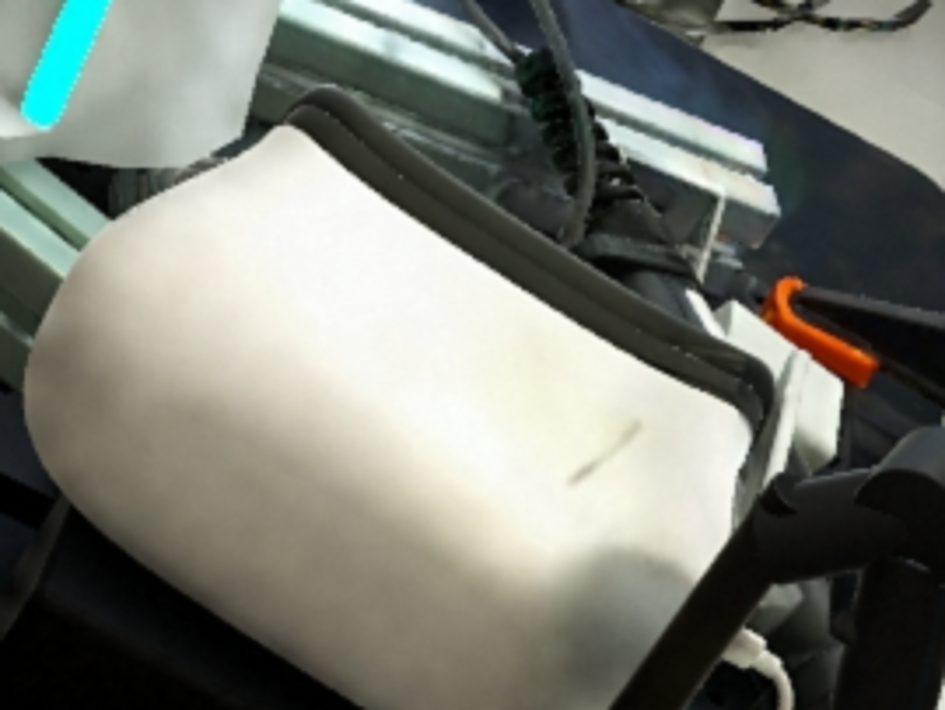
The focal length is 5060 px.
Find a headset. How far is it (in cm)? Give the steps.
Position in the image: (369, 480)
Endpoints: (268, 646), (513, 217)
Apparent span = sqrt((513 - 268)**2 + (646 - 217)**2) = 494 px
True span ~ 12.7 cm
Depth = focal length * true span / apparent span = 5060 * 12.7 / 494 = 130.1 cm
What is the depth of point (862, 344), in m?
1.651
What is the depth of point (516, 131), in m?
1.596
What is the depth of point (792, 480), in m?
1.172
